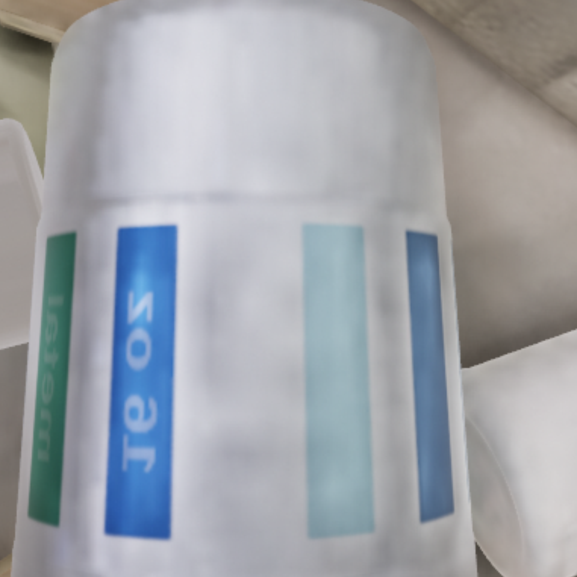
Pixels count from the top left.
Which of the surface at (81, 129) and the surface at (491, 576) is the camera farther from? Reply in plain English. Looks like the surface at (491, 576).
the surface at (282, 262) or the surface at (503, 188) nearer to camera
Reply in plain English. the surface at (282, 262)
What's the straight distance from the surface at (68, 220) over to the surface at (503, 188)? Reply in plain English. That's roughly 12.8 centimeters.
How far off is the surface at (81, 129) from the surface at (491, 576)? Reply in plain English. Approximately 16.2 centimeters.
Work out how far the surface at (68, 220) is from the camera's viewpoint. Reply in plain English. That's 14.2 centimeters.
